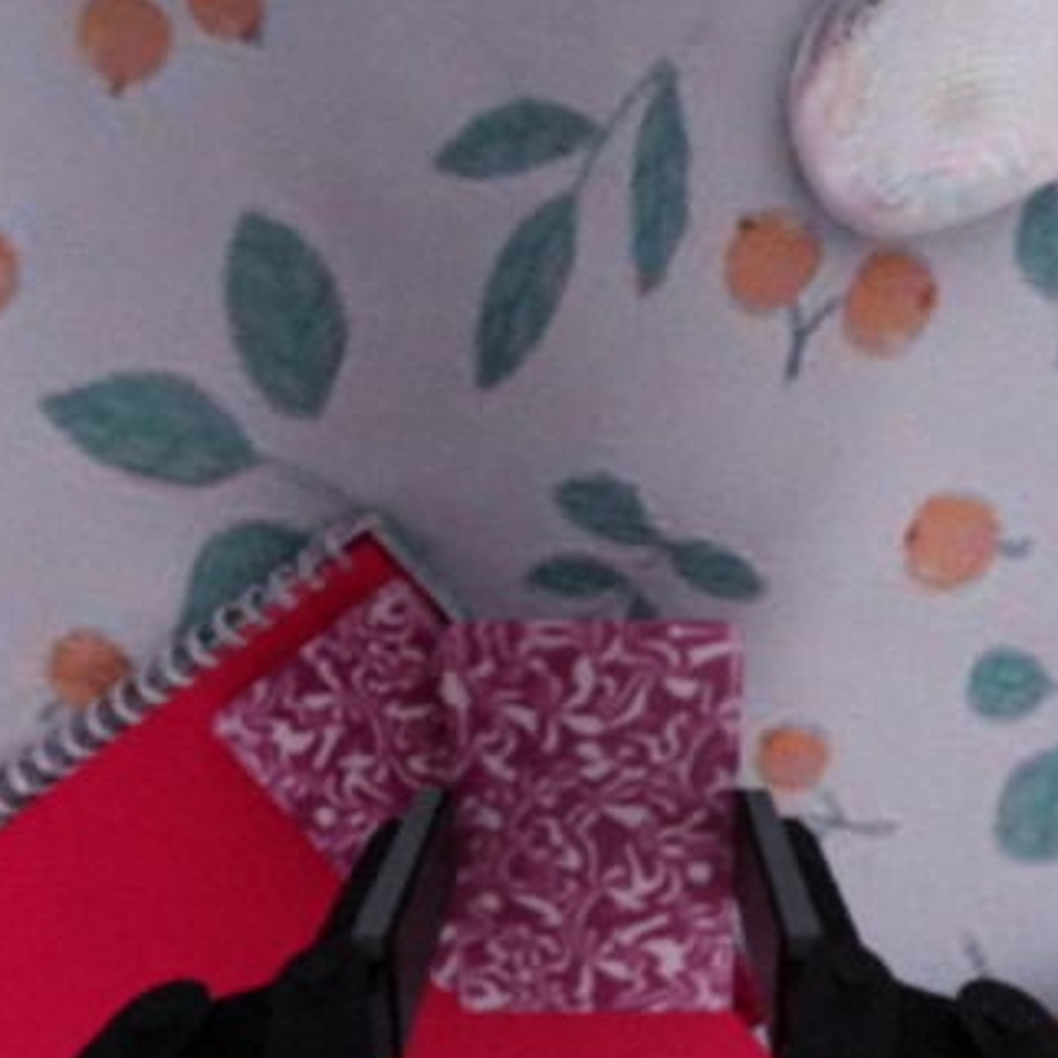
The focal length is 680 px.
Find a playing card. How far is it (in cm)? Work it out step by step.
Pixel: (547, 842)
Endpoints: (454, 816), (731, 816)
Apparent span = 731 - 454 = 277 px
Real span: about 5.5 cm
Depth = focal length * real span / apparent span = 680 * 5.5 / 277 = 13.5 cm
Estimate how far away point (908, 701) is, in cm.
17.8
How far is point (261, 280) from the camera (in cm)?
15.5
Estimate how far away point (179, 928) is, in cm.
16.9
